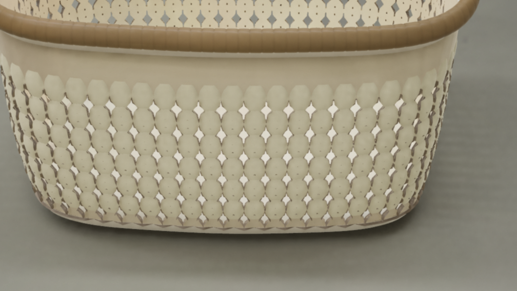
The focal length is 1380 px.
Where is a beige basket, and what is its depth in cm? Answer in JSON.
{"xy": [380, 111], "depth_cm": 78.1}
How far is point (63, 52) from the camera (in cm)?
76.1
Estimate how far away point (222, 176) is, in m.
0.886
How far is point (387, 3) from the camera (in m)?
0.954
